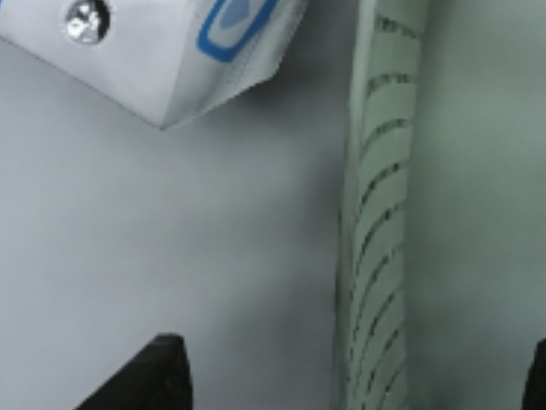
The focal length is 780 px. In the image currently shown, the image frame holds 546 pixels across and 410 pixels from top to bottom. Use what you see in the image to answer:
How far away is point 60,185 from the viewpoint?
21.5cm

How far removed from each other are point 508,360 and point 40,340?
126 millimetres

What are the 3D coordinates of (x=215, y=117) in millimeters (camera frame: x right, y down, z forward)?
(-14, -23, 205)

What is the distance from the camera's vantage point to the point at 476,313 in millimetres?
204

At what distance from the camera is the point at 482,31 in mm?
188

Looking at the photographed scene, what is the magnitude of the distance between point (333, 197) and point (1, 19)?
0.121 metres

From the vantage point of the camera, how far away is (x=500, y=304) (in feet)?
0.663

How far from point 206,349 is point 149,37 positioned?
13.8cm

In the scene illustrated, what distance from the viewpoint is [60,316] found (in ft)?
0.732

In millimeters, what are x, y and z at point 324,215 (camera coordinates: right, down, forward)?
(14, 3, 206)

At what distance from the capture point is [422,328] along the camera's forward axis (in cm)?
20.7

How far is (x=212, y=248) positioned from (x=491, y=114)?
81 mm

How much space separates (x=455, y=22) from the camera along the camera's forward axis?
0.619 feet

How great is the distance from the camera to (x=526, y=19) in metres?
0.185

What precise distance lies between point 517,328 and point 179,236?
9.3 centimetres

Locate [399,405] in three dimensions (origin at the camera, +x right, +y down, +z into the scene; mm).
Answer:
(33, 51, 201)

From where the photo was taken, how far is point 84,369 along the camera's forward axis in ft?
0.740
